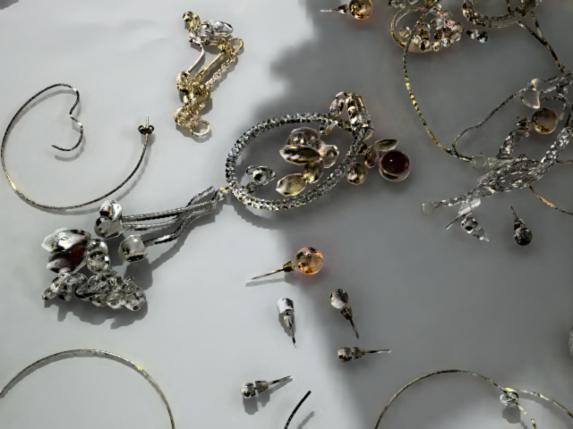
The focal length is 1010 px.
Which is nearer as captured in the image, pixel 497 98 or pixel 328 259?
pixel 328 259

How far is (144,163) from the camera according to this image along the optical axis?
0.341 m

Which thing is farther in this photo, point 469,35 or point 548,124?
point 469,35

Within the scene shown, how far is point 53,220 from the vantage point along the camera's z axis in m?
0.332

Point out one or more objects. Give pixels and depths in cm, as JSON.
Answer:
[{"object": "beaded jewellery", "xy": [447, 37], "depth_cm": 35.4}, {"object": "short gold chain bracelet", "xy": [209, 28], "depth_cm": 36.2}, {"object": "gold flower earring", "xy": [312, 162], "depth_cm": 33.1}, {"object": "silver necklace", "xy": [503, 158], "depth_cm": 33.2}]

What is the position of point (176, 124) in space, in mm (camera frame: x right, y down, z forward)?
(-38, -31, 348)

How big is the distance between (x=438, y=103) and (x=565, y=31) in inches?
2.20

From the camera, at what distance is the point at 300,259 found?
313 millimetres

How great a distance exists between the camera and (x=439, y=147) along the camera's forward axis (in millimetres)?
339

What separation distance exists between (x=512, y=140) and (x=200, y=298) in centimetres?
11.6

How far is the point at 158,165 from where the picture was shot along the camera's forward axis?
13.40 inches

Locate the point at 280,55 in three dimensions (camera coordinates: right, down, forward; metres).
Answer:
(-0.002, -0.057, 0.361)

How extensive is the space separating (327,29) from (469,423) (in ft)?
0.497

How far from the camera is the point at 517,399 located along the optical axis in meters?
0.291

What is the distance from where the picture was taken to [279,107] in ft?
1.147

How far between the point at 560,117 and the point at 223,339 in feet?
0.447

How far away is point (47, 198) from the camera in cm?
33.6

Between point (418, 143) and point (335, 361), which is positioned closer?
point (335, 361)
